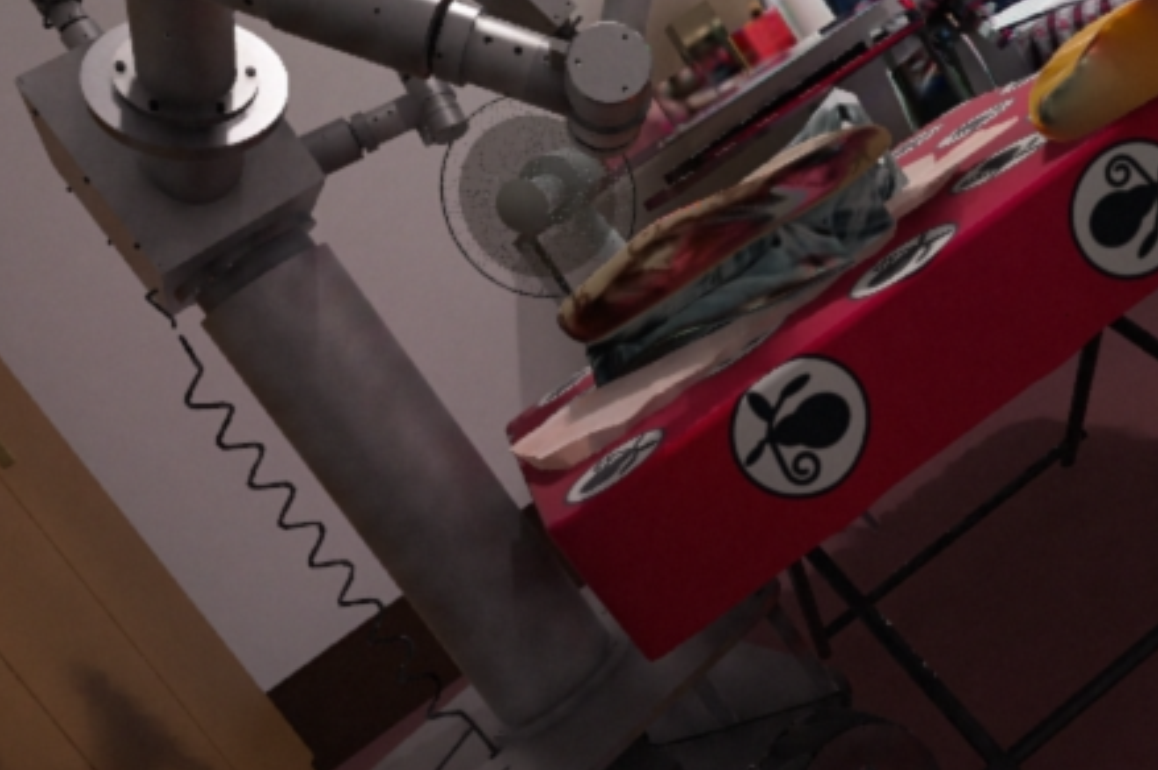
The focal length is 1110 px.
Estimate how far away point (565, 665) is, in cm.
119.3
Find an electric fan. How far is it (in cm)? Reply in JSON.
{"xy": [505, 209], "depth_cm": 180.3}
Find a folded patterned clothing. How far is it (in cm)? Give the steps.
Location: (826, 170)
Endpoints: (559, 324), (877, 125)
Apparent size = √((877 - 559)² + (324 - 125)²) = 375 px
True size ≈ 35.0 cm
Depth = focal length × true size / apparent size = 1110 × 35.0 / 375 = 103.6 cm
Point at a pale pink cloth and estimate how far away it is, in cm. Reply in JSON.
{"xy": [700, 357], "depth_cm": 100.6}
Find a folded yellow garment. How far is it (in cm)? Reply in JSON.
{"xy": [1111, 56], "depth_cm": 89.4}
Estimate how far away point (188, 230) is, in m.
1.032
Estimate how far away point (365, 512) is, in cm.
116.1
